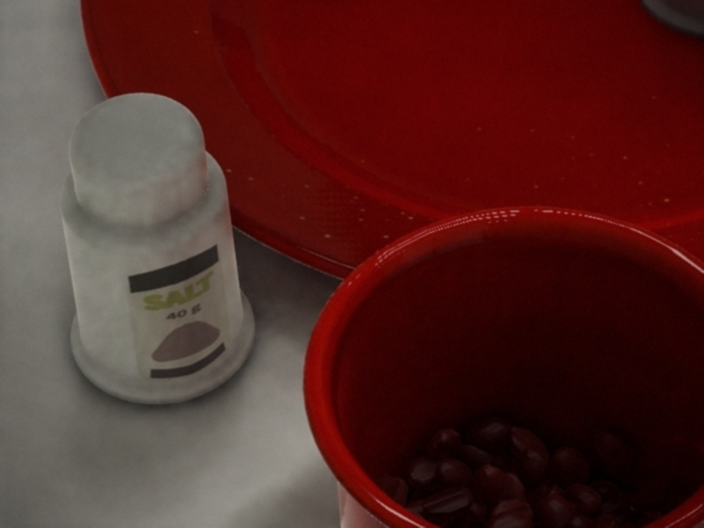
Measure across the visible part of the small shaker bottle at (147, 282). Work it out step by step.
Real size ≈ 3.8 cm
Opposite edges: (74, 292), (237, 270)
Size in pixels = √((237 - 74)² + (292 - 270)²) = 164 px
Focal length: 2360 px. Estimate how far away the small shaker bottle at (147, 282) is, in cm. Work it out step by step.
Depth = focal length · real size / size in pixels = 2360 · 3.8 / 164 = 54.7 cm
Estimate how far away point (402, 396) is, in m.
0.512
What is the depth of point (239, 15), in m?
0.647
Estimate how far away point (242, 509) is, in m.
0.541
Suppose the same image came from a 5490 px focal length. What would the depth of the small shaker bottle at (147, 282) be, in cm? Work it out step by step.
Depth = focal length · real size / size in pixels = 5490 · 3.8 / 164 = 127.2 cm
